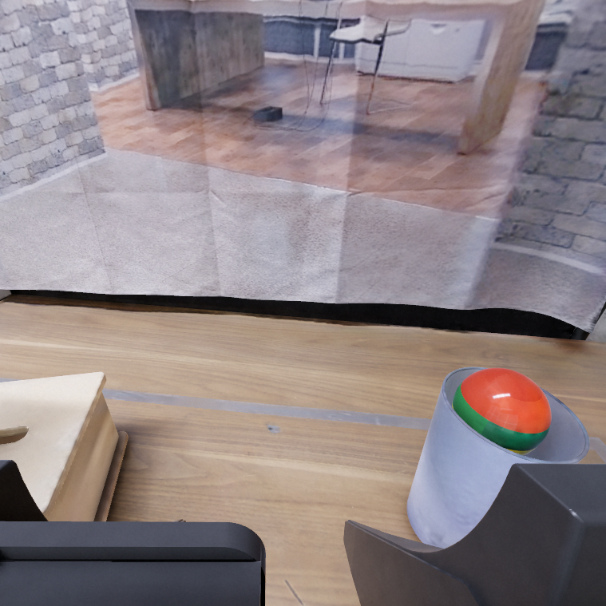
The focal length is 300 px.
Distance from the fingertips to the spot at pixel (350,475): twenty-five centimetres.
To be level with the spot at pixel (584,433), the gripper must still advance seven centimetres.
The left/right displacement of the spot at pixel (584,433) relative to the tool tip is twenty-two centimetres right.
